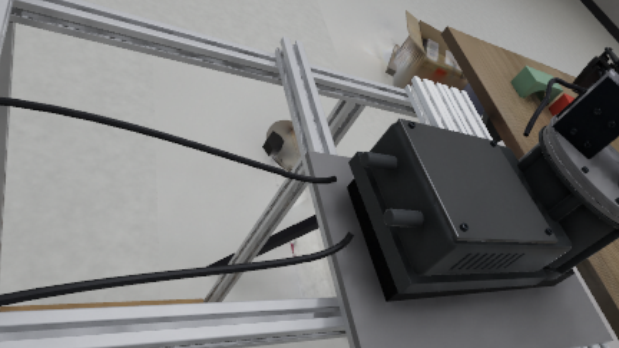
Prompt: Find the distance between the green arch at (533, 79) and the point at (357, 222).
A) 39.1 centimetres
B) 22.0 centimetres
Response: A) 39.1 centimetres

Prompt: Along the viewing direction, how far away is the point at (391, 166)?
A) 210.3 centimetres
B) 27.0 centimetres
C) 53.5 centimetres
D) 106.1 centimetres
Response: B) 27.0 centimetres

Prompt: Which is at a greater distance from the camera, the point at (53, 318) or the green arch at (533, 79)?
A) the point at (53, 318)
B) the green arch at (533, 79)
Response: B) the green arch at (533, 79)

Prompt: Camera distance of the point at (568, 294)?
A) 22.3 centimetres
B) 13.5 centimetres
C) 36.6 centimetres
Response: C) 36.6 centimetres

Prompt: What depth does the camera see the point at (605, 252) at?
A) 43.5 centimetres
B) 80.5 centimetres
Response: A) 43.5 centimetres

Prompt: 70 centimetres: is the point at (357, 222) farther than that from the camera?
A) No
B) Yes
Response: A) No

